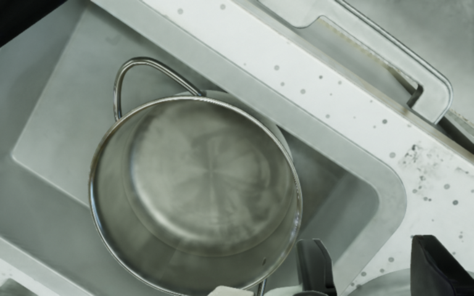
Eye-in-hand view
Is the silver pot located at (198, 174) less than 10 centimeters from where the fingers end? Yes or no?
no
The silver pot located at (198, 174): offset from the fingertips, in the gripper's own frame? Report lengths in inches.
2.9 to the left, then 1.2 down, then 8.0 forward
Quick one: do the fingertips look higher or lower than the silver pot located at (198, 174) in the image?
lower
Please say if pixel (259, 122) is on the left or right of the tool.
left
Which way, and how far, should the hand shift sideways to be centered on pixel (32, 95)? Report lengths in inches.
7.4 to the left
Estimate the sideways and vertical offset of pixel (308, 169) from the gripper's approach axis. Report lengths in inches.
0.1 to the right, then 1.0 down
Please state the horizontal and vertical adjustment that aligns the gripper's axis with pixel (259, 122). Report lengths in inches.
1.3 to the left, then 0.8 up
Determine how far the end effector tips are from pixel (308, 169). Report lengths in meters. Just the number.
0.198
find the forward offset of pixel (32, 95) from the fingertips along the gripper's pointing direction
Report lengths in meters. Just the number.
0.203
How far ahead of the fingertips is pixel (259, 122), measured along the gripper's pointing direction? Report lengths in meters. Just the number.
0.136
